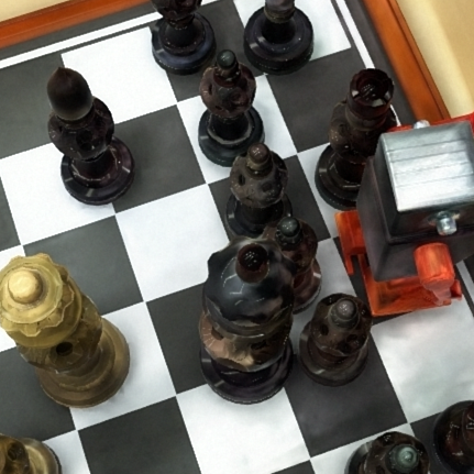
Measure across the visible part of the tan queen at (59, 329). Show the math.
Physical size ≈ 3.0 cm
Edges: (22, 357), (94, 303)
Apparent size = √((94 − 22)² + (357 − 303)²) = 90 px
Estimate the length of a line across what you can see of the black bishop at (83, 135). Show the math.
Physical size ≈ 2.3 cm
Edges: (57, 148), (114, 121)
Apparent size = √((114 − 57)² + (148 − 121)²) = 63 px
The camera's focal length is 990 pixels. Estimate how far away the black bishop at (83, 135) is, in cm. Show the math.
Depth = focal length × physical size / apparent size = 990 × 2.3 / 63 = 36.1 cm
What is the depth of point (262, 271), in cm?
27.4
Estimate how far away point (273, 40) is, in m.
0.415
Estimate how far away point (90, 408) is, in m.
0.379
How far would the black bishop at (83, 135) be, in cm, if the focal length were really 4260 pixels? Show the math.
Depth = focal length × physical size / apparent size = 4260 × 2.3 / 63 = 155.5 cm
